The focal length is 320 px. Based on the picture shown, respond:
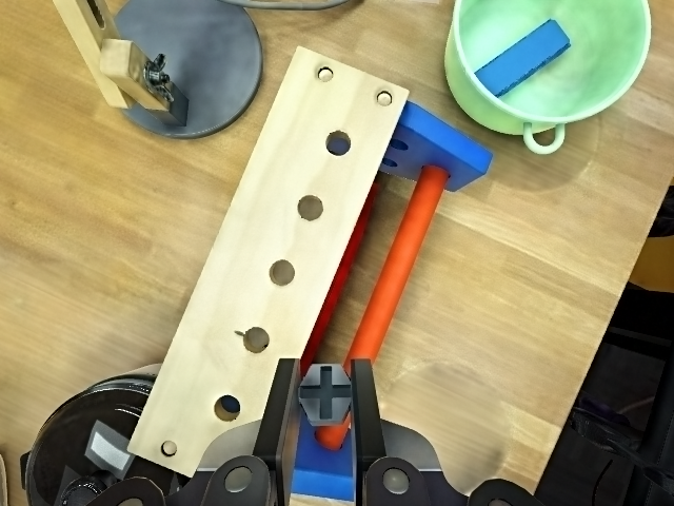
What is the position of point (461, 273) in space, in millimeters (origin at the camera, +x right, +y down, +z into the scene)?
(118, 19, 299)

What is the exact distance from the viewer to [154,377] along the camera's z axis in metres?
0.245

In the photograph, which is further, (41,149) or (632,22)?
(41,149)

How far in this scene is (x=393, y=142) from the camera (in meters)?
0.228

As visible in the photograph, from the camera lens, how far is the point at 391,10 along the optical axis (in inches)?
12.06

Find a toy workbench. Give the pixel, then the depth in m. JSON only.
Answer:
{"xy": [309, 135], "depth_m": 0.181}

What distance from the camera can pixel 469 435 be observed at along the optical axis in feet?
0.967

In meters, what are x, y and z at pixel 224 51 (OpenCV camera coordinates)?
(-0.105, -0.188, 0.296)

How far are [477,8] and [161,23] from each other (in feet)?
0.974

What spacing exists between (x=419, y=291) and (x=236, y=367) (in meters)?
0.183

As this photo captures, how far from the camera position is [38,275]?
29.8cm

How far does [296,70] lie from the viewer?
182 mm

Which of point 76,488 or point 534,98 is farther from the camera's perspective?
point 534,98

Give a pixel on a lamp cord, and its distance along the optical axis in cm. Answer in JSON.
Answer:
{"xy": [312, 5], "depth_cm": 28.8}

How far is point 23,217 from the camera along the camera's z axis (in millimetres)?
300

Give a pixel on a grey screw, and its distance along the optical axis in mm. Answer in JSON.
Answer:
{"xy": [334, 393], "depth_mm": 104}

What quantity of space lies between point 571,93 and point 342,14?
0.230m

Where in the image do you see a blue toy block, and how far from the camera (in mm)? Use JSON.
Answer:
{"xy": [515, 63], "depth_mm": 287}

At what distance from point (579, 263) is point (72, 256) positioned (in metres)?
0.478

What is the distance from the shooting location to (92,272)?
0.979ft

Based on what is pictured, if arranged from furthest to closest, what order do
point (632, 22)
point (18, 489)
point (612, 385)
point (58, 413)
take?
point (612, 385)
point (18, 489)
point (632, 22)
point (58, 413)
